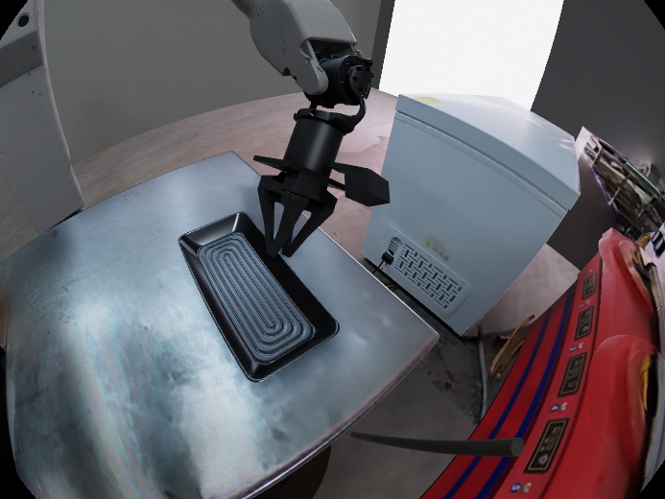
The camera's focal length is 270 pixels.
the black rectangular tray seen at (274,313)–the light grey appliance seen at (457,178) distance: 29.2 inches
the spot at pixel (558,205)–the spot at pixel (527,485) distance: 26.6 inches
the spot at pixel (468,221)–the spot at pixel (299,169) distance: 29.2 inches
